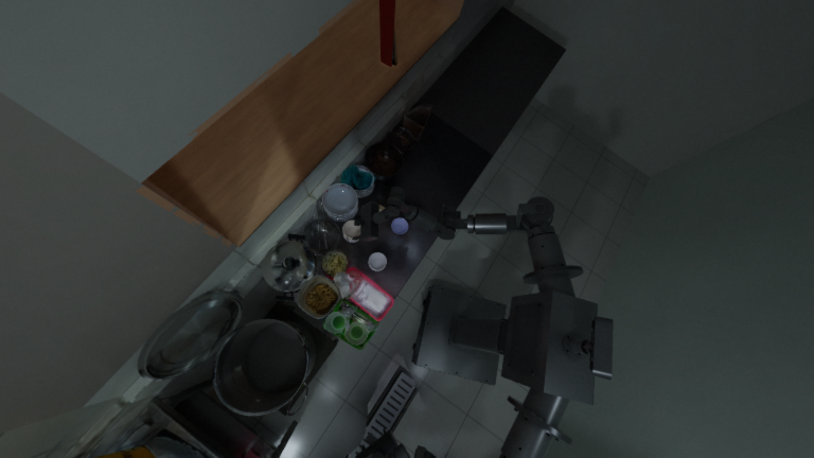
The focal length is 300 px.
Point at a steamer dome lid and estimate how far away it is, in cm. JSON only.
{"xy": [281, 269], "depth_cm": 131.5}
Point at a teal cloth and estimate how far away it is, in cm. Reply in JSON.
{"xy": [354, 178], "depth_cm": 156.0}
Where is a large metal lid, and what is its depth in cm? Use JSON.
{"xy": [187, 341], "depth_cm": 120.3}
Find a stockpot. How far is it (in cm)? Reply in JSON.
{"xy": [252, 368], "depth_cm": 167.7}
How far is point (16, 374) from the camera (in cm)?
67.9
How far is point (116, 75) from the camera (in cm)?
48.9
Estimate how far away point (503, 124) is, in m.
2.000
